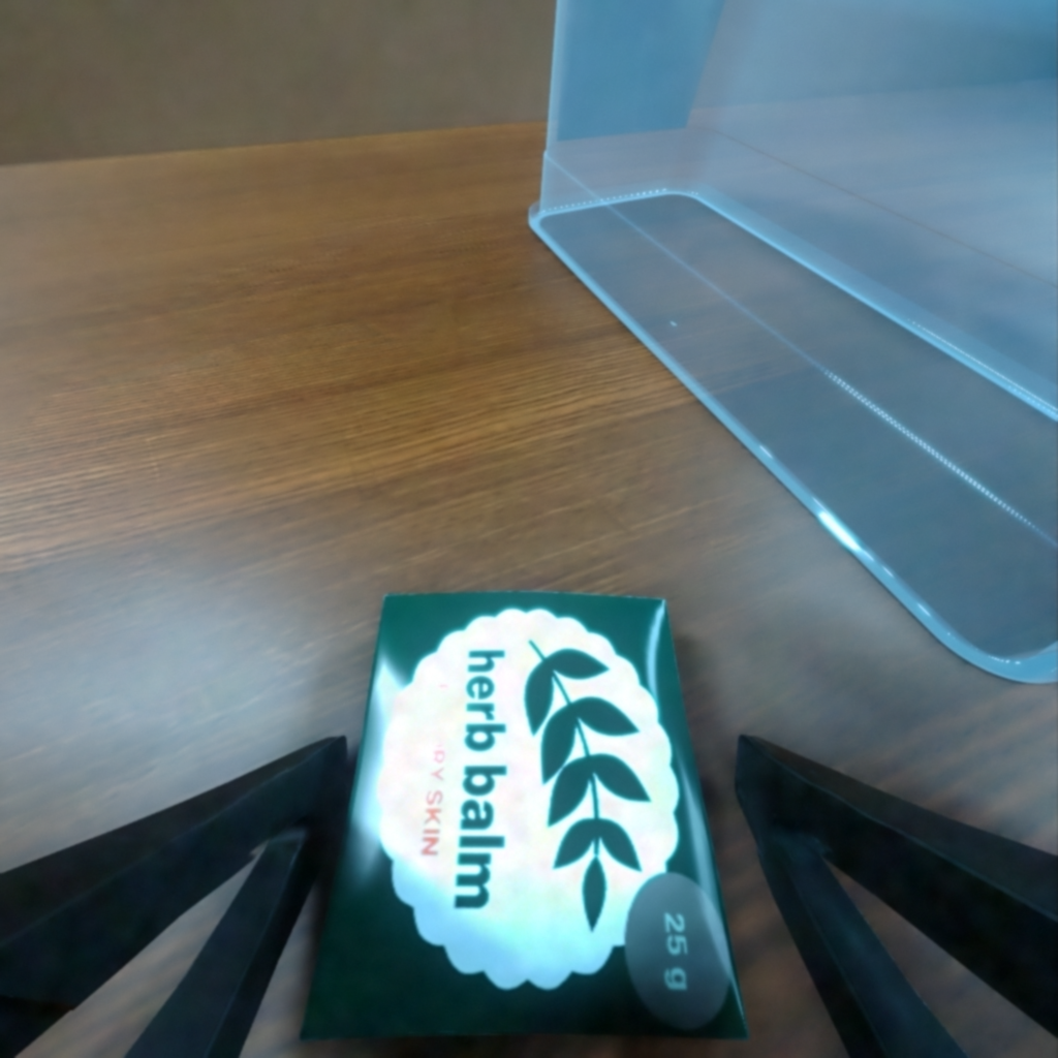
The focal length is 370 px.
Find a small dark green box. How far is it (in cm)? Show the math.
Location: (580, 878)
Edge pixels: (347, 816), (706, 815)
Apparent span = sqrt((706 - 347)^2 + (816 - 815)^2) = 359 px
Actual span ≈ 6.0 cm
Depth = focal length * actual span / apparent span = 370 * 6.0 / 359 = 6.2 cm
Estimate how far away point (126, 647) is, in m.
0.100
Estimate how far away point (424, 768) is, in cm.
6.5
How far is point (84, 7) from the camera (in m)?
0.235
